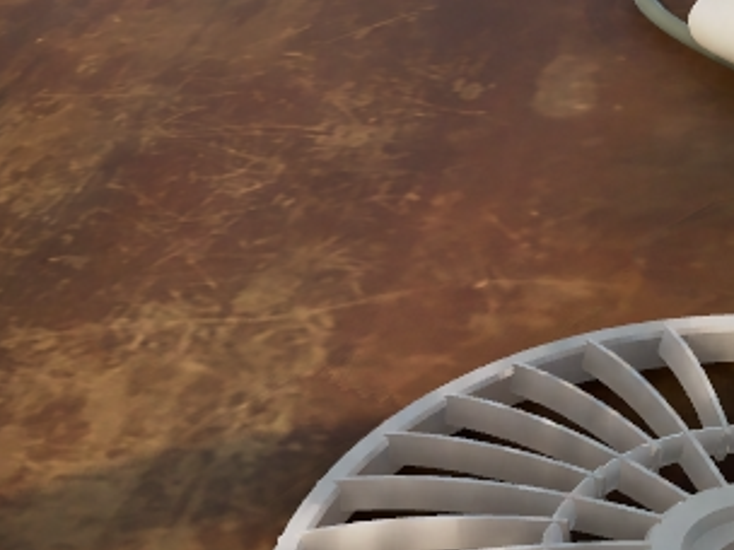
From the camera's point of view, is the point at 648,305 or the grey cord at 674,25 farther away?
That's the grey cord at 674,25.

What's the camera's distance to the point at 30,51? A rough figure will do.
The camera is 61cm from the point at 30,51.

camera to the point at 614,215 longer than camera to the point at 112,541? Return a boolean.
true

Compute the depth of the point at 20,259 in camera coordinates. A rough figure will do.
I'd say 51cm.

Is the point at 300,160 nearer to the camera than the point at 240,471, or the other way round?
Closer: the point at 240,471

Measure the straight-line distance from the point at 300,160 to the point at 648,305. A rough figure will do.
~12cm

